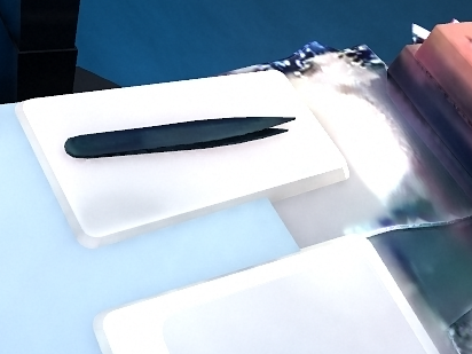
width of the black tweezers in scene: 14 millimetres
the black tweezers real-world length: 102 millimetres
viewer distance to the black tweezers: 254 millimetres
